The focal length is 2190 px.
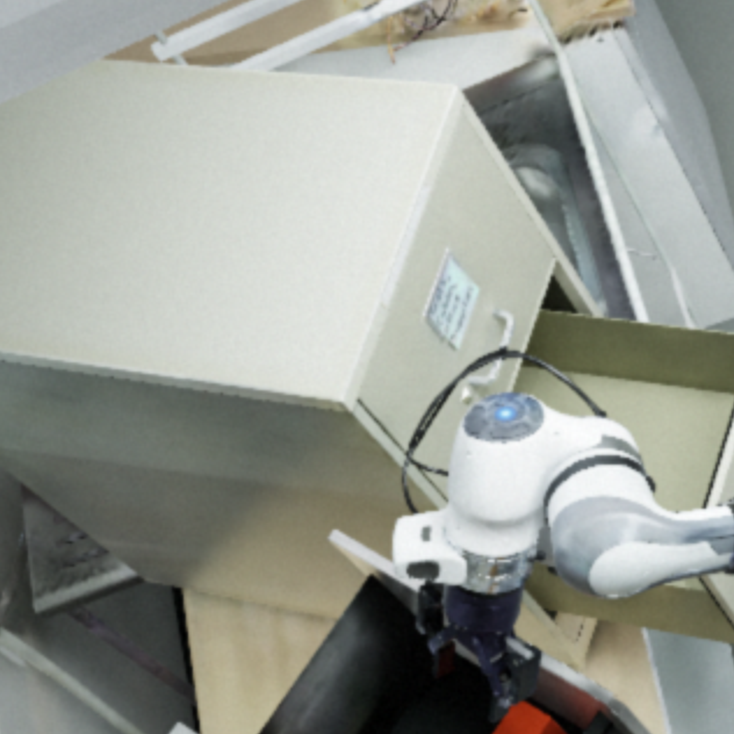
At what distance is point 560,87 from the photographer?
3.327m

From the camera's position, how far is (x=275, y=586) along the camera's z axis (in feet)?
9.801

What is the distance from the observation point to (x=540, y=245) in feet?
8.502

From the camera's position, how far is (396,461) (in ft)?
7.716

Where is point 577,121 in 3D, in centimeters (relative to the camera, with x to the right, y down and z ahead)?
(30.5, -35.4, 320.8)

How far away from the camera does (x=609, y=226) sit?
3093mm

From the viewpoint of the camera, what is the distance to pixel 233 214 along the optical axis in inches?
95.07

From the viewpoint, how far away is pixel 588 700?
7.061 ft

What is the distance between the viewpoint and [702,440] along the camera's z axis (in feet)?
9.103

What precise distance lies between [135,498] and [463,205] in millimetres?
661

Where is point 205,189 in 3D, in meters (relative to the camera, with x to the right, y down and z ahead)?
(-0.176, -0.193, 2.449)

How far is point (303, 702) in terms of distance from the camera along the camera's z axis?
2.345 meters

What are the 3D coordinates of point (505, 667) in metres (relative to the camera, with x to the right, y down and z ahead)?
(0.131, 0.285, 2.066)

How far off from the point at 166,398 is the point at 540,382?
67.2 centimetres
